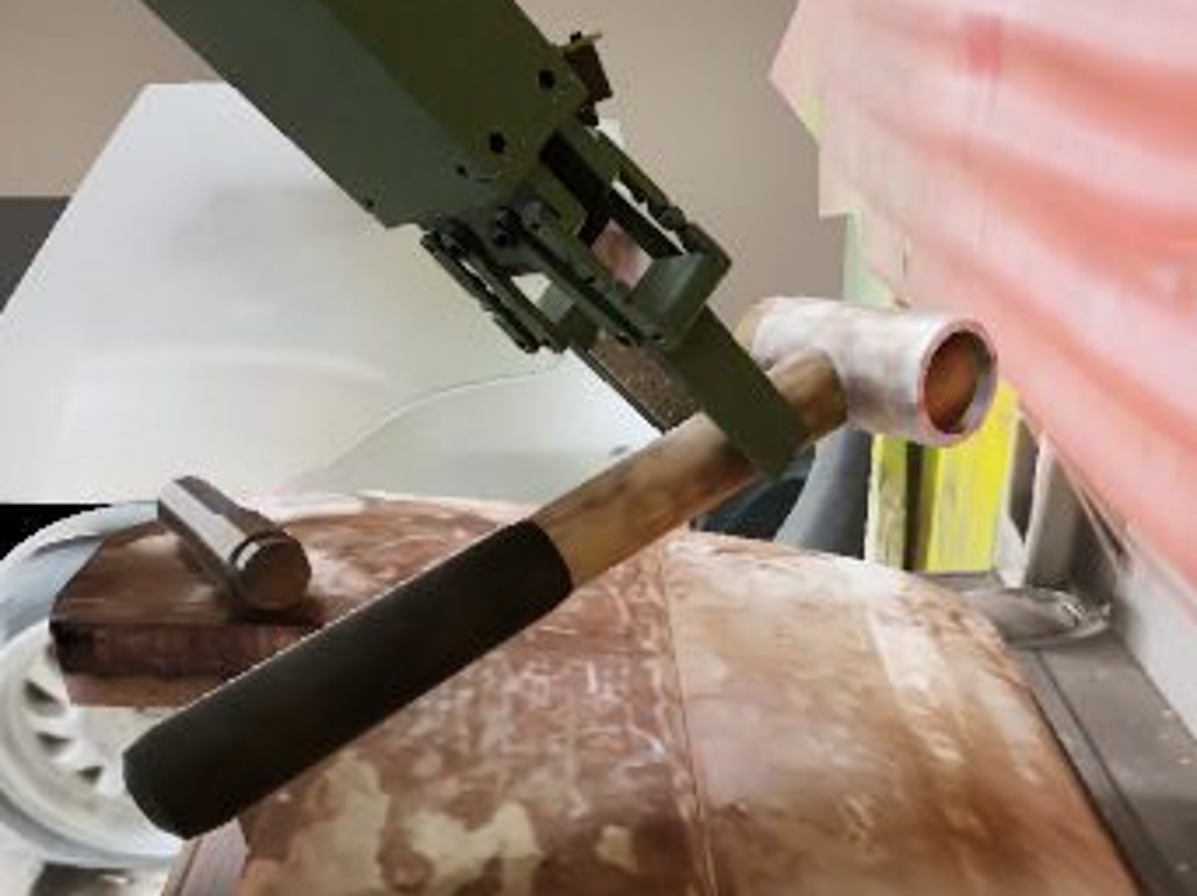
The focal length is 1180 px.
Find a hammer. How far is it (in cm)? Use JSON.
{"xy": [218, 750], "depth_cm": 32.0}
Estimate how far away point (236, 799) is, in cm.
32.5
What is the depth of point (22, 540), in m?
1.554
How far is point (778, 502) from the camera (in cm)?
212.2
